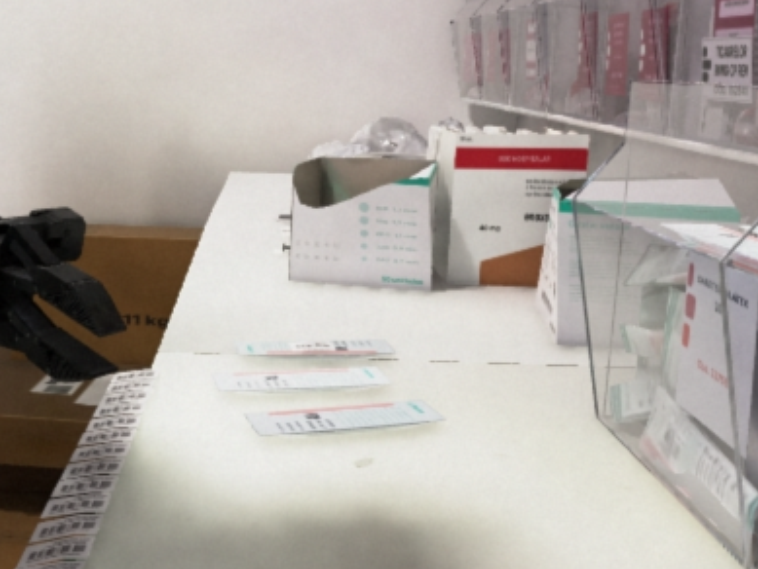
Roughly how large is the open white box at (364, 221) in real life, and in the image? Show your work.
True span: about 14.7 cm
Endpoints: (290, 217), (434, 225)
Span in pixels = sqrt((434 - 290)^2 + (225 - 217)^2) = 144 px
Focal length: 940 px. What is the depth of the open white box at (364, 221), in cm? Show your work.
Depth = focal length * true span / span in pixels = 940 * 14.7 / 144 = 96.0 cm
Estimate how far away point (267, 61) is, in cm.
193.5
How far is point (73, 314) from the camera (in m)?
0.706
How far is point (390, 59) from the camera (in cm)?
193.0
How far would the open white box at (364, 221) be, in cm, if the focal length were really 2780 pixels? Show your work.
Depth = focal length * true span / span in pixels = 2780 * 14.7 / 144 = 283.8 cm
